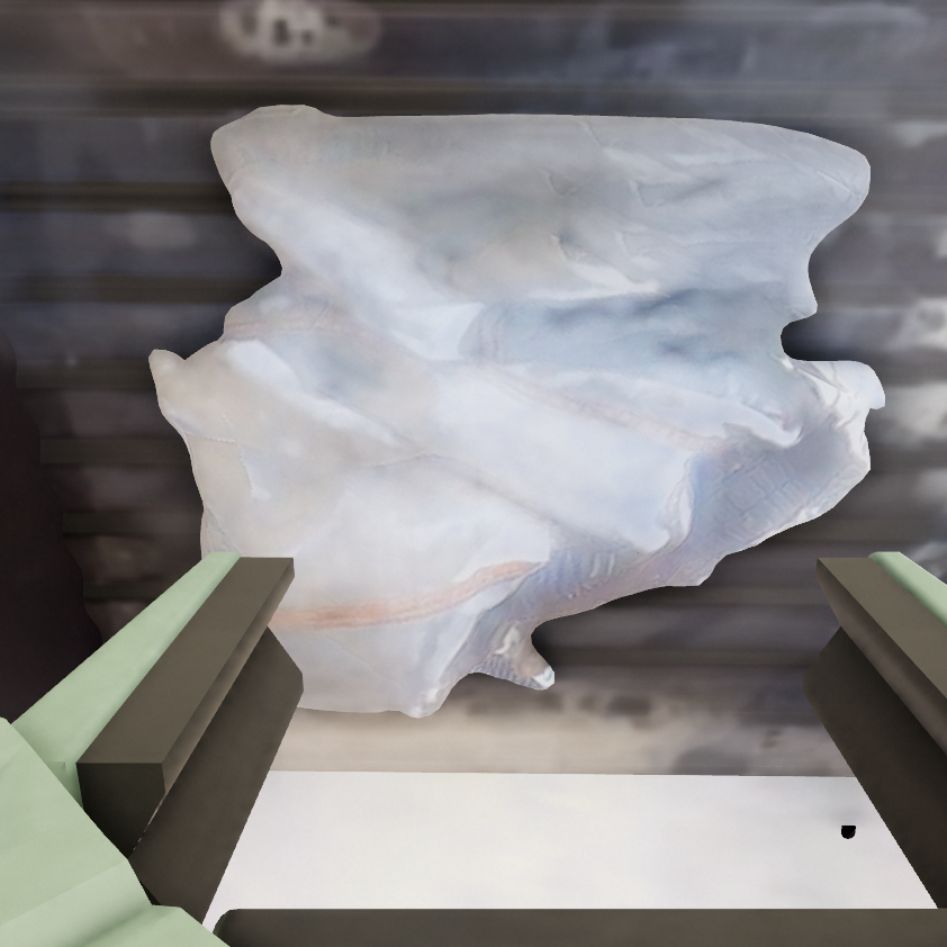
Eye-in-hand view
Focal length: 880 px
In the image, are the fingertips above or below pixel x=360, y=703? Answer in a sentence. In the image, the fingertips are above pixel x=360, y=703.
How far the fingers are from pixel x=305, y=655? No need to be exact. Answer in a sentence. The distance separating pixel x=305, y=655 from the fingertips is 3 in.
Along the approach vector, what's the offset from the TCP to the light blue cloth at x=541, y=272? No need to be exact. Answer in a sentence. Measured along the approach axis, the fingertips are short of the light blue cloth at x=541, y=272 by 2 in.
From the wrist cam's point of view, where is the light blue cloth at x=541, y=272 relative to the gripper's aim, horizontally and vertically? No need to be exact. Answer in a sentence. Lining up the fingers on the light blue cloth at x=541, y=272 means moving them 0 in left and 2 in up.
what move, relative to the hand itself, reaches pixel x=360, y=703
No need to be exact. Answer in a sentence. To land the fingertips on pixel x=360, y=703, translate the gripper 2 in left, 2 in down and 2 in forward.
